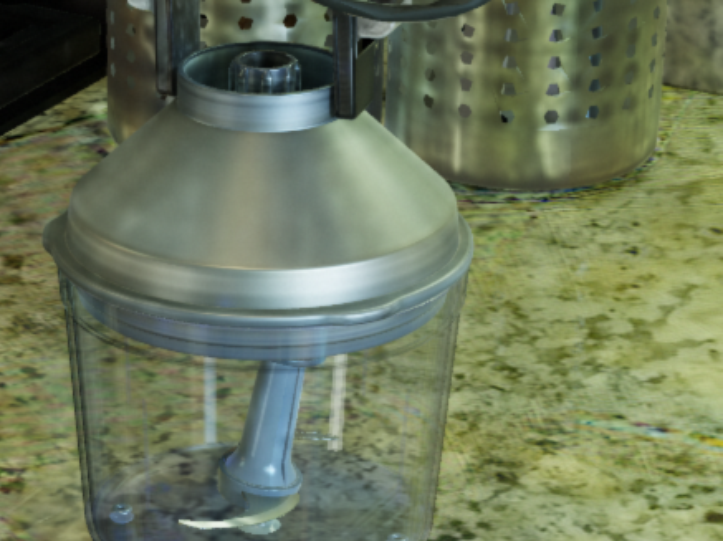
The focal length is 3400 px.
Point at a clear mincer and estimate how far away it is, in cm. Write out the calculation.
Location: (229, 493)
Endpoints: (77, 436), (444, 434)
Size in pixels = √((444 − 77)² + (436 − 434)²) = 367 px
Real size ≈ 11.9 cm
Depth = focal length × real size / size in pixels = 3400 × 11.9 / 367 = 110.2 cm
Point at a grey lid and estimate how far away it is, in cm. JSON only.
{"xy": [344, 248], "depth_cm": 104.8}
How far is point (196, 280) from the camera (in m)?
1.046
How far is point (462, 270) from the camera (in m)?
1.080
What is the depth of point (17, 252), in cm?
137.4
